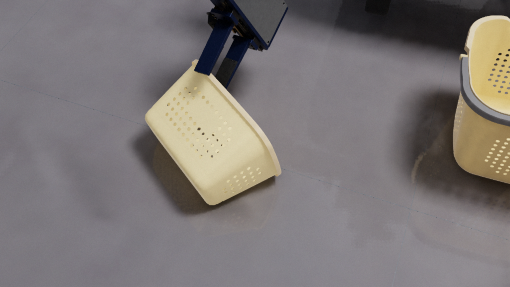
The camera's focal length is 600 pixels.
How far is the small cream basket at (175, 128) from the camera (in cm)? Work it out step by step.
Real size ~ 20.2 cm
Edge pixels: (172, 85), (250, 187)
Size in the image = sqrt((250 - 172)**2 + (187 - 85)**2) = 128 px
Depth = focal length * real size / size in the image = 600 * 20.2 / 128 = 94.7 cm
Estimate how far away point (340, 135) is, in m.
1.033
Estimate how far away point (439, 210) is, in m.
0.945
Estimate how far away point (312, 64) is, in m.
1.139
